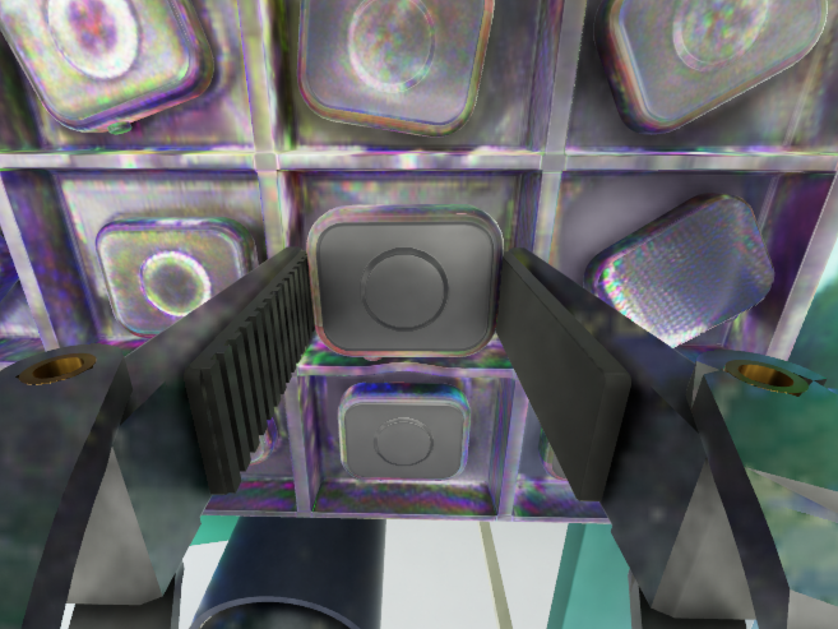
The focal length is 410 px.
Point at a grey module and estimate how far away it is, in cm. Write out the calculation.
Location: (390, 262)
Endpoints: (310, 284), (501, 279)
Size in pixels = √((501 − 310)² + (284 − 279)²) = 191 px
Physical size ≈ 4.7 cm
Depth = focal length × physical size / size in pixels = 410 × 4.7 / 191 = 10.1 cm
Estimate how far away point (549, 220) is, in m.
0.11
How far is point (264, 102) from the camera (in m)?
0.10
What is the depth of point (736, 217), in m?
0.12
